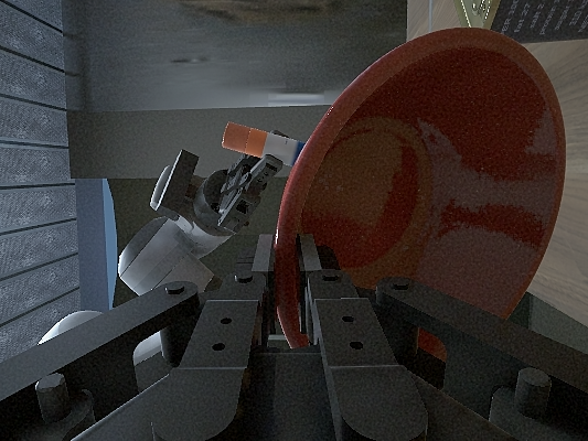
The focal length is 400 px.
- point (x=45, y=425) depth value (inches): 2.8
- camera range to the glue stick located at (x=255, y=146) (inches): 16.1
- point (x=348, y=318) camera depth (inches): 3.3
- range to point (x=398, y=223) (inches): 9.3
